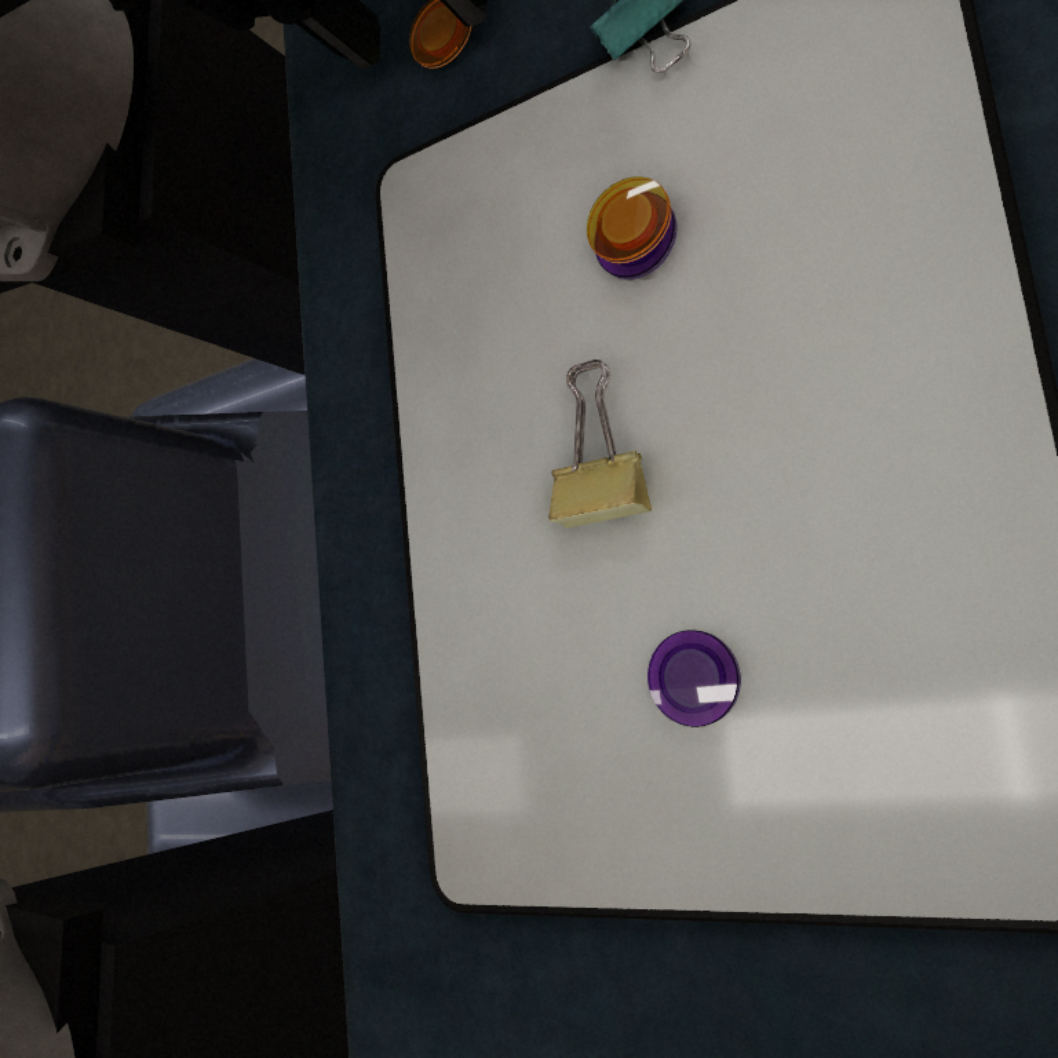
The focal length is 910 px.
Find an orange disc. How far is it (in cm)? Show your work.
Position in the image: (642, 200)
Opposite edges: (595, 253), (662, 186)
Size in pixels = sqrt((662 - 595)**2 + (253 - 186)**2) = 95 px
Actual size ~ 3.0 cm
Distance from the camera = focal length * actual size / size in pixels = 910 * 3.0 / 95 = 28.7 cm
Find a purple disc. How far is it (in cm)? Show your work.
Position in the image: (686, 693)
Opposite edges: (694, 630), (694, 727)
Size in pixels = 727 - 630 = 97 px
Actual size ~ 3.0 cm
Distance from the camera = focal length * actual size / size in pixels = 910 * 3.0 / 97 = 28.1 cm
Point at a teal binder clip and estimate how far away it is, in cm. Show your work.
Position in the image: (624, 26)
Opposite edges: (596, 36), (687, 36)
Size in pixels = 687 - 596 = 91 px
Actual size ~ 3.2 cm
Distance from the camera = focal length * actual size / size in pixels = 910 * 3.2 / 91 = 32.0 cm
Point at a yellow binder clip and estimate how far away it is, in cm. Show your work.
Position in the image: (597, 500)
Opposite edges: (572, 366), (601, 521)
Size in pixels = sqrt((601 - 572)**2 + (521 - 366)**2) = 158 px
Actual size ~ 5.7 cm
Distance from the camera = focal length * actual size / size in pixels = 910 * 5.7 / 158 = 32.8 cm
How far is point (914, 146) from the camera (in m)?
0.273
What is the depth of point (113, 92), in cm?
45.7
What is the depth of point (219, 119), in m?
0.513
